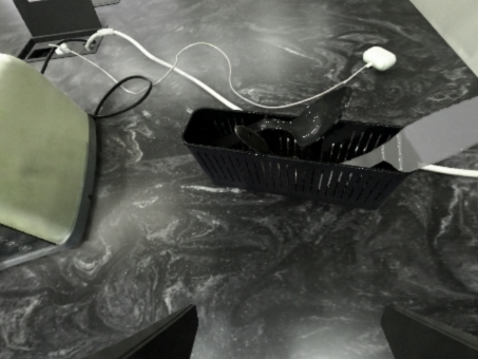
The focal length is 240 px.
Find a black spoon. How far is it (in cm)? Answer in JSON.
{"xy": [311, 121], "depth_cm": 26.5}
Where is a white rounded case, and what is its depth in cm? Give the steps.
Location: (380, 56)
Edge pixels: (363, 54), (395, 62)
Span in pixels = sqrt((395 - 363)**2 + (62 - 54)**2) = 33 px
Actual span ~ 6.2 cm
Depth = focal length * actual span / span in pixels = 240 * 6.2 / 33 = 45.1 cm
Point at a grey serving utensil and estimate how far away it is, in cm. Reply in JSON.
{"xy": [408, 154], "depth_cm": 24.3}
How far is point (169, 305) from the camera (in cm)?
29.4
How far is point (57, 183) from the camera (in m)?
0.319
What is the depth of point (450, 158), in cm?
36.5
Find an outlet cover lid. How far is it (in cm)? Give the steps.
Location: (71, 7)
Edge pixels: (22, 18), (93, 8)
Span in pixels = sqrt((93 - 22)**2 + (18 - 8)**2) = 72 px
Actual span ~ 19.7 cm
Depth = focal length * actual span / span in pixels = 240 * 19.7 / 72 = 65.7 cm
